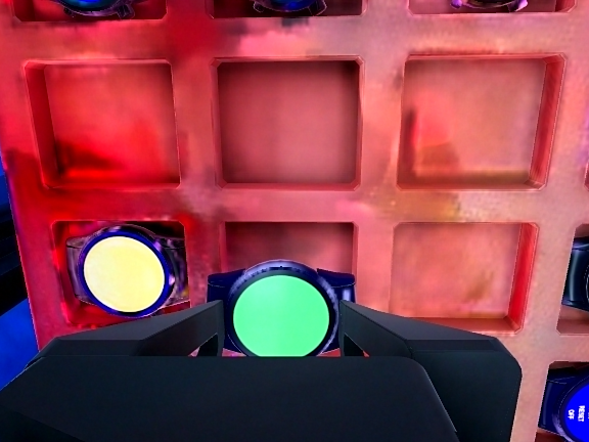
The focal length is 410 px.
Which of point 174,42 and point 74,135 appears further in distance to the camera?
point 74,135

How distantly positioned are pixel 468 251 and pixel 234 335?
0.341ft

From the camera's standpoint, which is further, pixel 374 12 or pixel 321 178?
pixel 321 178

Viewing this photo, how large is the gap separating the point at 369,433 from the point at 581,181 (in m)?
0.145

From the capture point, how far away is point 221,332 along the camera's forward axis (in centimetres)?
14.4

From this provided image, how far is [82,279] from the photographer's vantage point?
0.173m

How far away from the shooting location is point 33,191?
6.38 inches

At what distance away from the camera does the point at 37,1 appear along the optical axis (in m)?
0.154

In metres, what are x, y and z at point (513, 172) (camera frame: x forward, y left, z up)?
(0.166, -0.088, 0.020)

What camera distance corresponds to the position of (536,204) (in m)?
0.157

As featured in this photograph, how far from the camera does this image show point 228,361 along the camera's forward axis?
6.9 centimetres

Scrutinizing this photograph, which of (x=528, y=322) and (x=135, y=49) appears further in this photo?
(x=528, y=322)

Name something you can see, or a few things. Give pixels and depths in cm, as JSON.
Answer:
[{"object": "round smartwatch", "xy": [124, 260], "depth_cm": 17.0}]

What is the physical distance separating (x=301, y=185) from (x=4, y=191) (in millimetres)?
404

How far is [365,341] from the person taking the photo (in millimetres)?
106

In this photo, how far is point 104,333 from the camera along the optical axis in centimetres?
8.2

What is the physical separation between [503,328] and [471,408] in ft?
0.377

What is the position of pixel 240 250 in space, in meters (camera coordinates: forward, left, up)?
(0.179, 0.024, -0.013)
